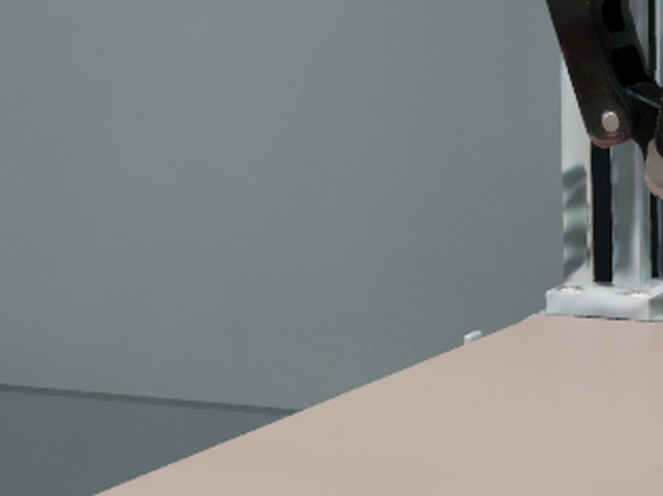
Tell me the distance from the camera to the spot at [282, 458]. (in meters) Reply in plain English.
I'd estimate 1.16 m.
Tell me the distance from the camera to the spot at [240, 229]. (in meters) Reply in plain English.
I'd estimate 2.17 m.
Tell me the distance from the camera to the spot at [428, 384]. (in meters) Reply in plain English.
I'd estimate 1.29 m.
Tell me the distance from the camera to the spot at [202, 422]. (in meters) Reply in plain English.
I'd estimate 2.19 m.
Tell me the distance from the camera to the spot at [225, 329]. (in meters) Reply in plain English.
I'd estimate 2.19 m.
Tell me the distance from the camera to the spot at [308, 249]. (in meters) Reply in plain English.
I'd estimate 2.15 m.
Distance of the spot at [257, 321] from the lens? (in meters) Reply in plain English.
The spot at [257, 321] sits about 2.18 m away.
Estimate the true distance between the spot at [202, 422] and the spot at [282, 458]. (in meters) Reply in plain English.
Around 1.03 m.
